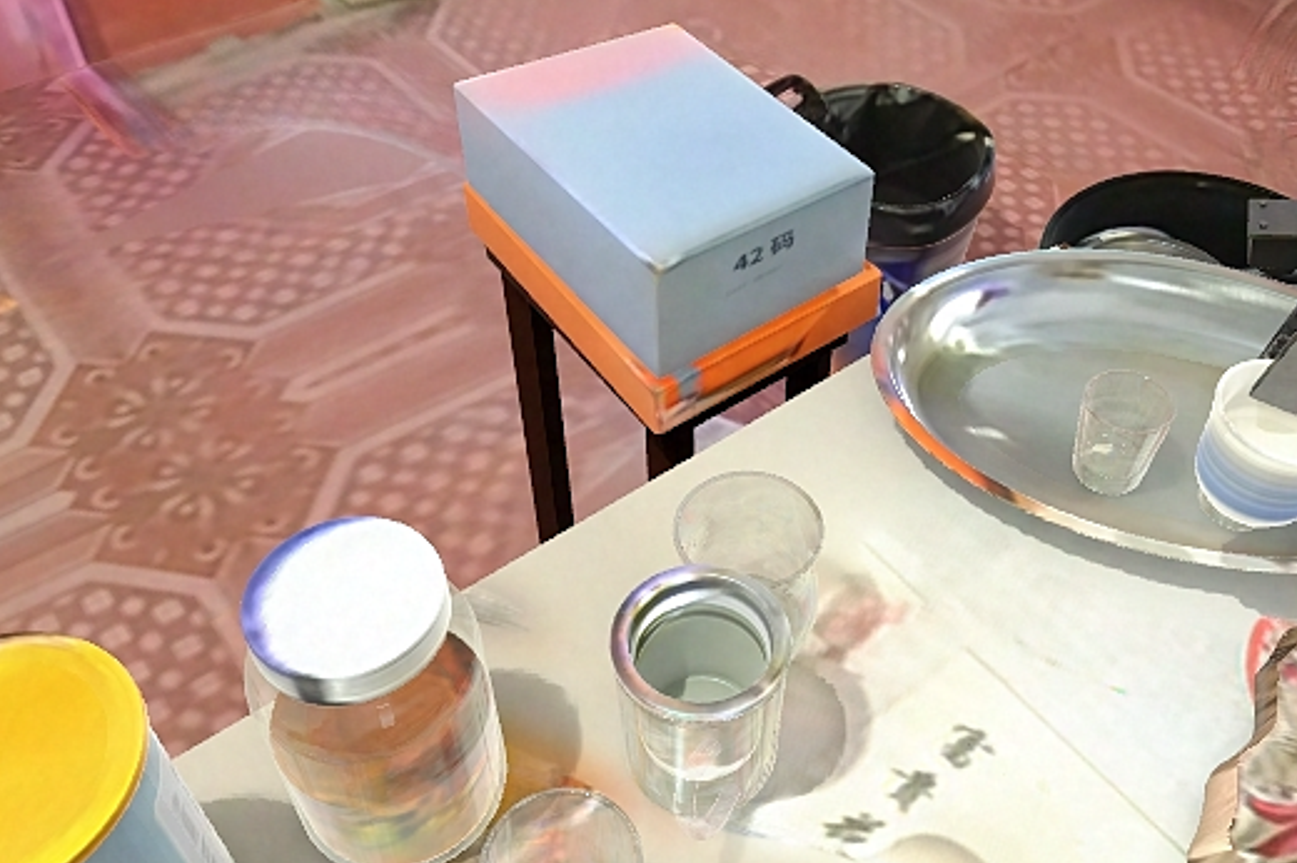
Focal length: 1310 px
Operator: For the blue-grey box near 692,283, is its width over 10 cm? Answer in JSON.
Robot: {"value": true}
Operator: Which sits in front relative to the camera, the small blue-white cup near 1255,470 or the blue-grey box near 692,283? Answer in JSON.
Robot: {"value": "small blue-white cup"}
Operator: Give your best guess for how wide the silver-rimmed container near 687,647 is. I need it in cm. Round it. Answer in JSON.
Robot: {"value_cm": 7}
